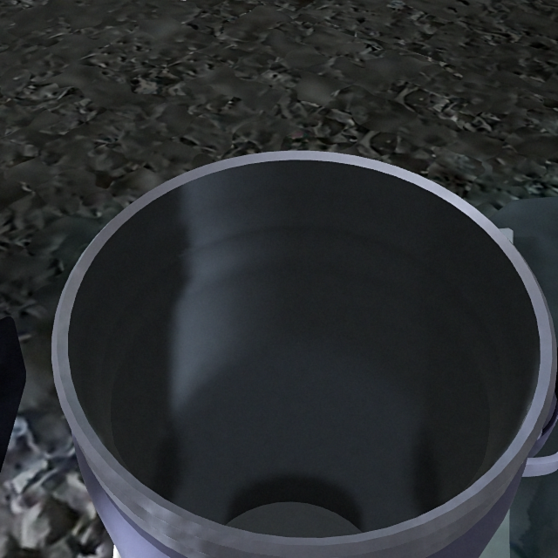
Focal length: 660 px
From the hand camera, give the surface at <237, 284>'s vertical offset from the gripper centerline. I need it in mm. Should be 7 mm up.
Left or right: which way must the jaws travel to line up with the surface at <345, 452>? I'm going with right.
What's the left/right, up/down, in/out move that gets the jaws onto the surface at <235, 350>? I need it in mm. 11 mm to the left, 13 mm down and 17 mm forward.
